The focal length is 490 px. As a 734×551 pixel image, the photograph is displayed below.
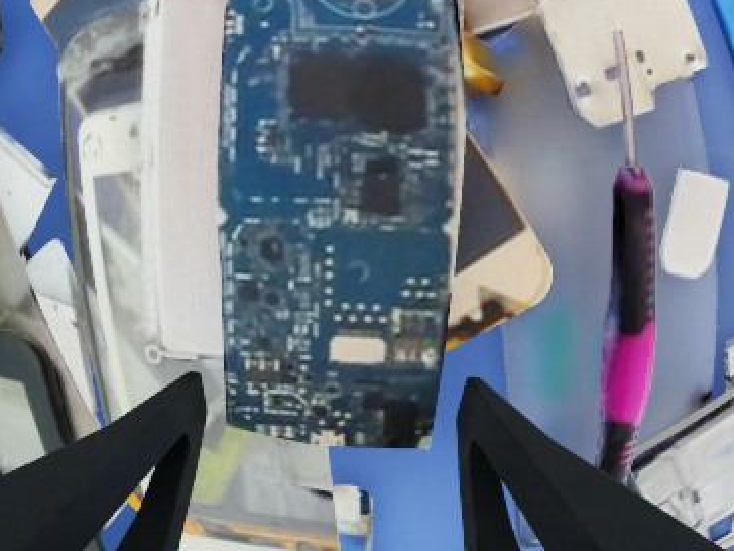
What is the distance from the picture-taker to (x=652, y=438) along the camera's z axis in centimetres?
14.0

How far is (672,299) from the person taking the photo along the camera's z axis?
129 millimetres

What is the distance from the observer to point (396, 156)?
96 millimetres

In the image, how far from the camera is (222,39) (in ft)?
0.306

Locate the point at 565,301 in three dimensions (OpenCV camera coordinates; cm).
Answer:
(5.7, 0.7, 13.3)

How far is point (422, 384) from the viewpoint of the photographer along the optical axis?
105 millimetres

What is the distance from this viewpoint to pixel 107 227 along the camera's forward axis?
0.110 metres

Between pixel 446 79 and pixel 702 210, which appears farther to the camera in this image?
pixel 702 210

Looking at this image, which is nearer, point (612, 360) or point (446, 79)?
point (446, 79)

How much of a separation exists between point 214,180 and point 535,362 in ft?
0.336

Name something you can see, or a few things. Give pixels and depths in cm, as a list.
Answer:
- beige shield plate [573, 21]: 10.6 cm
- blue circuit board [307, 336]: 10.3 cm
- pale rectangular plate [200, 338]: 10.5 cm

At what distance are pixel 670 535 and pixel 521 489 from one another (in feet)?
0.091

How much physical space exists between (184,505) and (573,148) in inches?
5.12

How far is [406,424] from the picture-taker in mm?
107

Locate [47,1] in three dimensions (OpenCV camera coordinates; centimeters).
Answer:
(-9.1, -8.2, 10.6)

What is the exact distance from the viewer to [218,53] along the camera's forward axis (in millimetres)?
94
